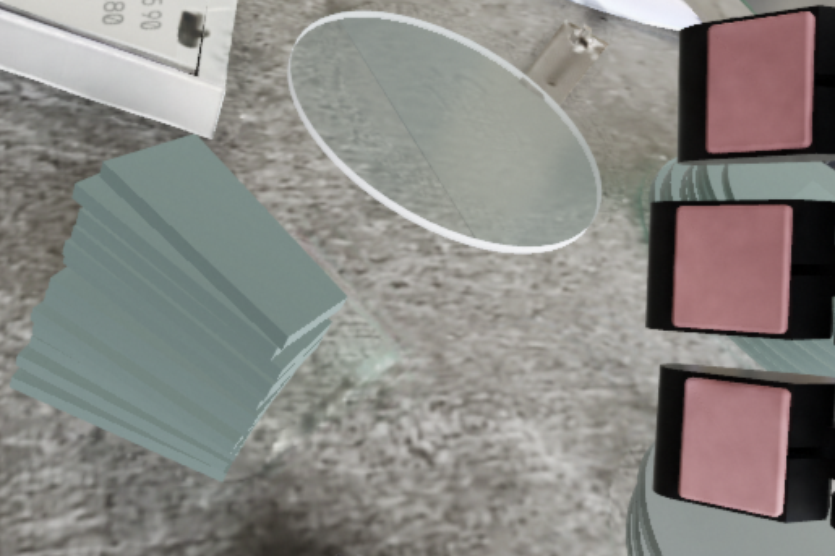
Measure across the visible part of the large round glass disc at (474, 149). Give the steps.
Actual span ~ 16.8 cm
Opposite edges: (295, 42), (593, 221)
Apparent span = sqrt((593 - 295)**2 + (221 - 42)**2) = 348 px
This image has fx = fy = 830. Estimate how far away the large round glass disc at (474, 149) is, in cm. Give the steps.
Depth = focal length * actual span / apparent span = 830 * 16.8 / 348 = 40.1 cm
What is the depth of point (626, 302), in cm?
38.1
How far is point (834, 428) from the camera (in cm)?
15.4
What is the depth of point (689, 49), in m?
0.160
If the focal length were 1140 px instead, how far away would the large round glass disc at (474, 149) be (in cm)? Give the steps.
Depth = focal length * actual span / apparent span = 1140 * 16.8 / 348 = 55.0 cm
